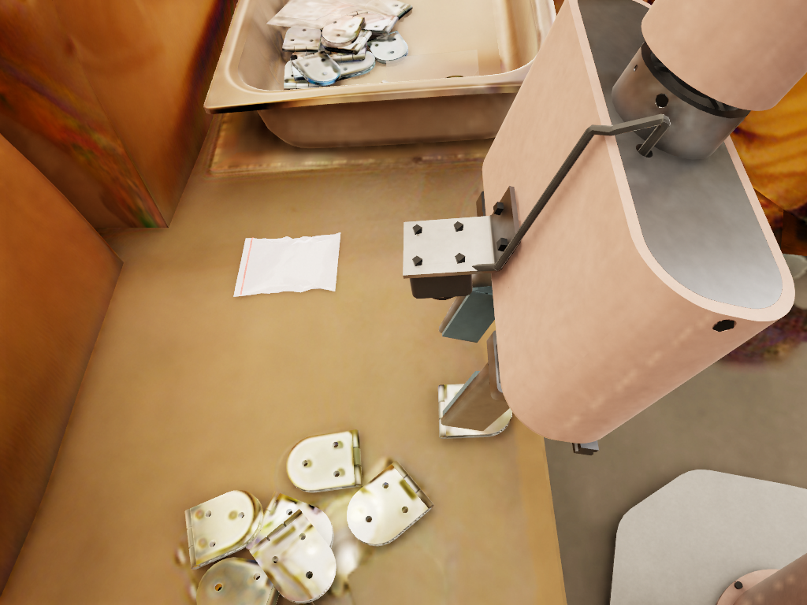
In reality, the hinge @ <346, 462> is 4 cm wide.
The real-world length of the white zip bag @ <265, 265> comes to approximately 7 cm.
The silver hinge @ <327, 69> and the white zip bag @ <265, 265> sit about 21 cm from each other.
